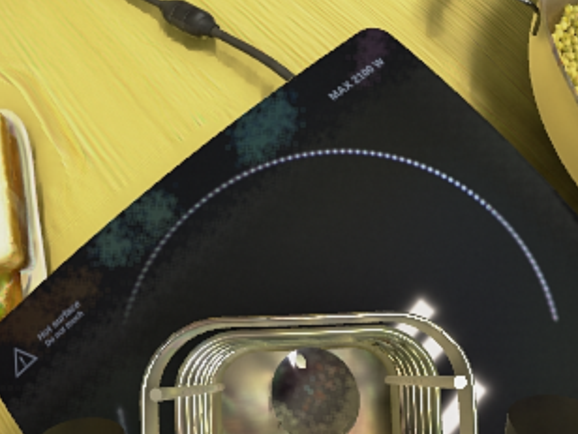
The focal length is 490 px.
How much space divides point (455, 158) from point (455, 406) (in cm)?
11.7

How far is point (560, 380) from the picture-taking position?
194 mm

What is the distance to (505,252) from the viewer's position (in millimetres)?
214

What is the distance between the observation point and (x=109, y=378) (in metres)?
0.201

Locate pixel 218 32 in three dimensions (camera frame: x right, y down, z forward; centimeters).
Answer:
(-4.4, -11.4, 28.7)

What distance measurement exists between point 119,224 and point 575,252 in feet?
0.727

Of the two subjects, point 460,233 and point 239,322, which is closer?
point 239,322

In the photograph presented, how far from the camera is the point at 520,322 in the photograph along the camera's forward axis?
203mm

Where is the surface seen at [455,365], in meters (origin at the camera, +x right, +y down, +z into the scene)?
(0.040, 0.035, 0.109)

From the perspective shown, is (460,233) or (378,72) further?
(378,72)

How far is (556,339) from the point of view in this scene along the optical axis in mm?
200

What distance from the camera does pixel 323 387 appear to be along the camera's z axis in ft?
0.600

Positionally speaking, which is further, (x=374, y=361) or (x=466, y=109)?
(x=466, y=109)

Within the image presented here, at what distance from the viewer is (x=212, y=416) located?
175 mm

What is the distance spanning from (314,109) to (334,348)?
0.115 meters

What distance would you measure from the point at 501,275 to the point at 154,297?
158 mm

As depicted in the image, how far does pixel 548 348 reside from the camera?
19.9 cm

